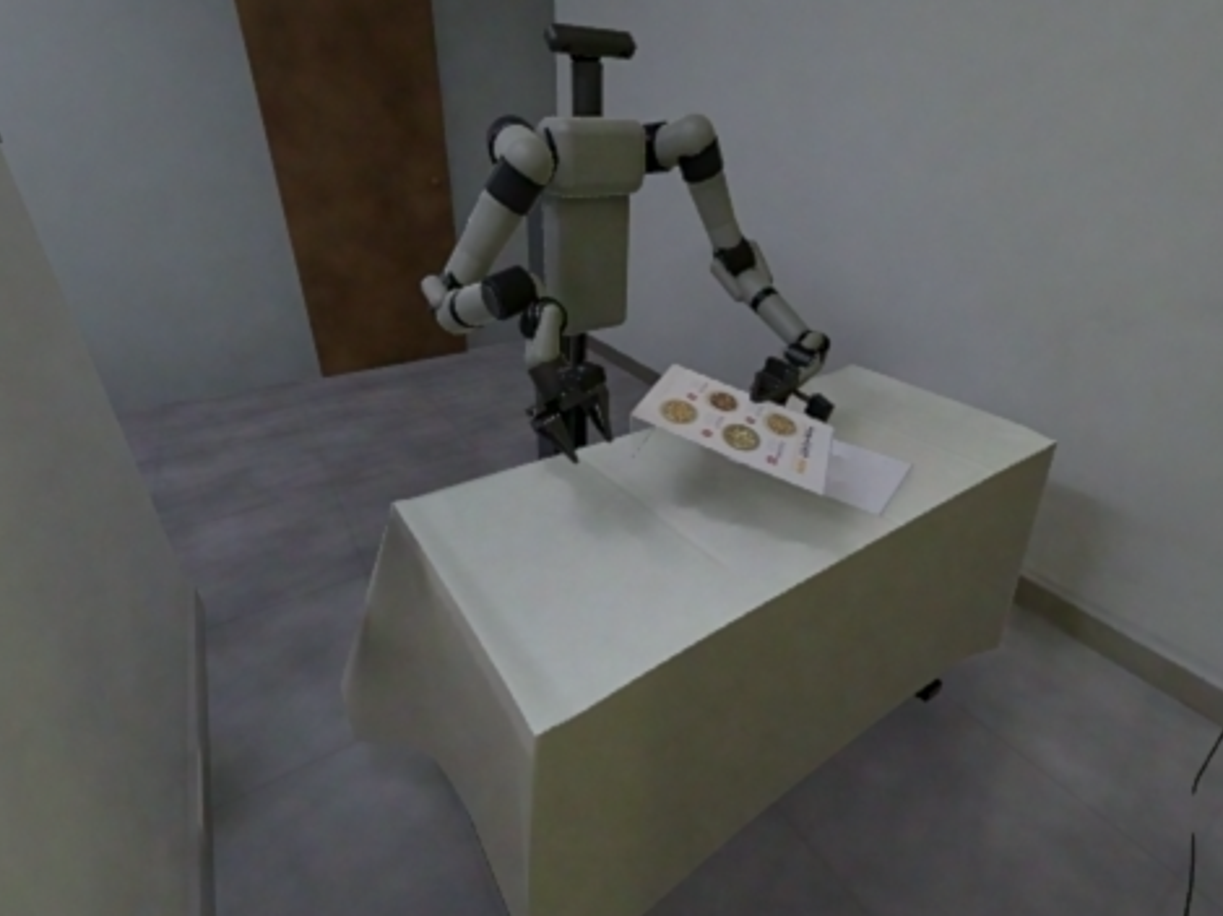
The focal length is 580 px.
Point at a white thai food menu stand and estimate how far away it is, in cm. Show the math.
Position in the image: (763, 446)
Opposite edges: (637, 407), (832, 447)
Size in pixels = √((832 − 637)² + (447 − 407)²) = 199 px
Physical size ≈ 31.6 cm
Depth = focal length × physical size ÷ size in pixels = 580 × 31.6 ÷ 199 = 92.1 cm
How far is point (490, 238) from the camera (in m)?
0.992
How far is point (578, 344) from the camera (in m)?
1.411
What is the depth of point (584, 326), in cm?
124.4
